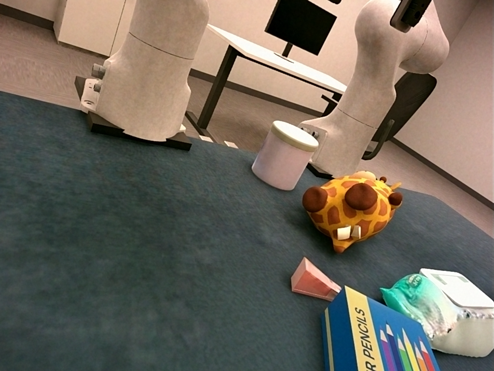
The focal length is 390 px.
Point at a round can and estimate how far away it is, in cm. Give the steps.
Position in the image: (287, 168)
Edges: (259, 151), (301, 173)
Span in the image = √((301 − 259)² + (173 − 151)²) = 47 px
True span ≈ 9.0 cm
Depth = focal length × true span / span in the image = 390 × 9.0 / 47 = 74.7 cm
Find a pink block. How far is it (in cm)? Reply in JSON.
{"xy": [307, 274], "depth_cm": 45.8}
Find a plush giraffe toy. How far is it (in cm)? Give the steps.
Position in the image: (352, 213)
Edges: (343, 176), (373, 235)
Span in the image = √((373 − 343)² + (235 − 176)²) = 66 px
True span ≈ 10.2 cm
Depth = focal length × true span / span in the image = 390 × 10.2 / 66 = 60.3 cm
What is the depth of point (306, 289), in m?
0.469
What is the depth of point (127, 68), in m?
0.597
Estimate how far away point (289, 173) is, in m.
0.713
